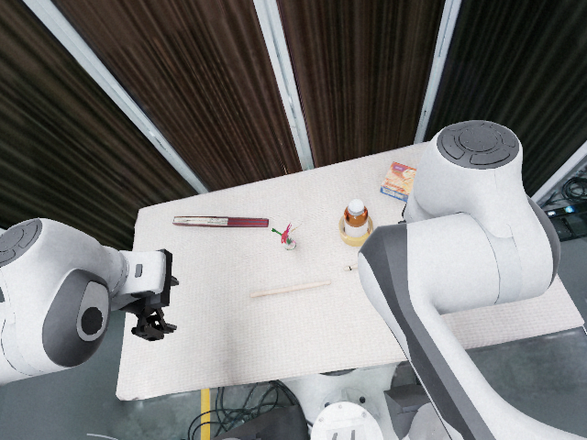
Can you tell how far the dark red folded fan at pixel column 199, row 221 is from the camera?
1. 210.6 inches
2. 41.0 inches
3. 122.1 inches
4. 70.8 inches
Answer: 2
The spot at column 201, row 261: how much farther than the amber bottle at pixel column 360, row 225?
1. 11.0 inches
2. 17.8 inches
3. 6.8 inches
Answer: 3
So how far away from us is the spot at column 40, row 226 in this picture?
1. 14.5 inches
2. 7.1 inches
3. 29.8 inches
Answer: 1
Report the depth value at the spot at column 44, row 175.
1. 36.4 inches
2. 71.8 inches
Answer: 1
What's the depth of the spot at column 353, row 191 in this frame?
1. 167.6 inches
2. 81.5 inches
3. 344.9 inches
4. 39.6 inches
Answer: 4
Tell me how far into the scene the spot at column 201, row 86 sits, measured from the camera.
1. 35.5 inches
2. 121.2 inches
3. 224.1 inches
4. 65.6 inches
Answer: 1
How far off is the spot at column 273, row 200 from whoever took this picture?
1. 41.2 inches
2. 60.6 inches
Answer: 1
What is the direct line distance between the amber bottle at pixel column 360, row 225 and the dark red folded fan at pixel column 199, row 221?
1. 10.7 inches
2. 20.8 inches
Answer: 2
